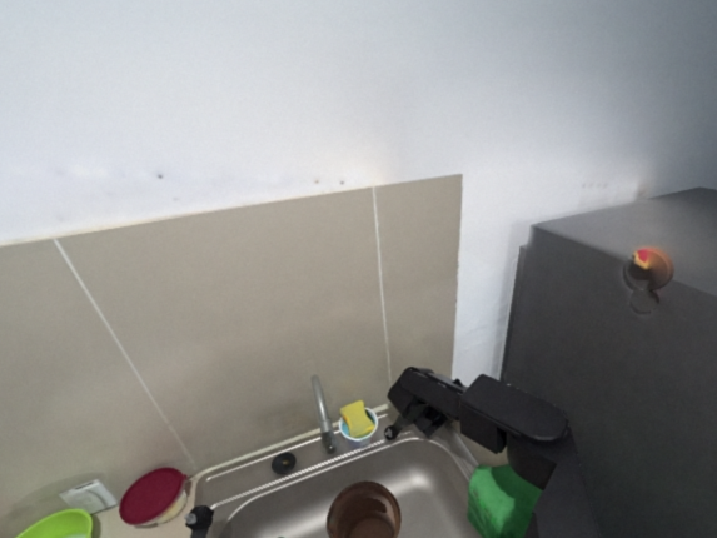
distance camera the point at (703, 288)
That's 432 millimeters.
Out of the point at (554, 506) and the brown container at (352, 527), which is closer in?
The point at (554, 506), I think.
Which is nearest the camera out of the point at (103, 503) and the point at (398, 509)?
The point at (398, 509) is the nearer one.
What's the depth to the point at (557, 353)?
709 millimeters, roughly.
